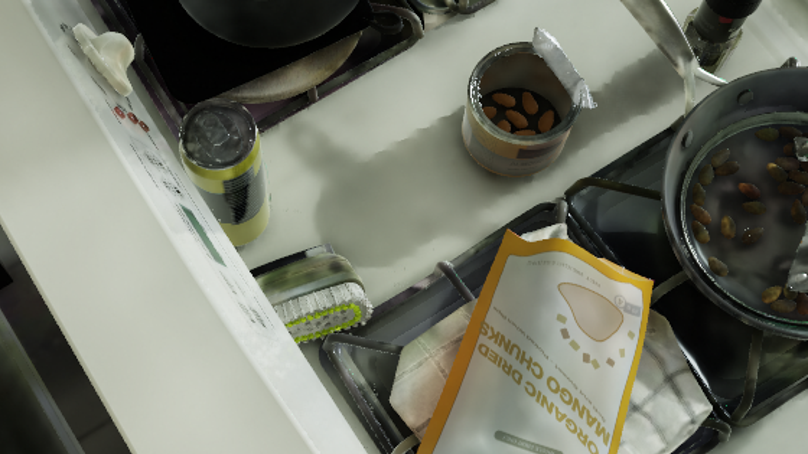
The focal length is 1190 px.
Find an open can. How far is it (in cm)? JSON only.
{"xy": [547, 77], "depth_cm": 92.8}
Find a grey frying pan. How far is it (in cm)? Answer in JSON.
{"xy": [652, 18], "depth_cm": 85.5}
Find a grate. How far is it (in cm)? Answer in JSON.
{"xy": [341, 337], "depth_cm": 86.8}
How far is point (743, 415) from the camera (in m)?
0.85
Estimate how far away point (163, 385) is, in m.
0.62
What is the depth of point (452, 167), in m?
0.94
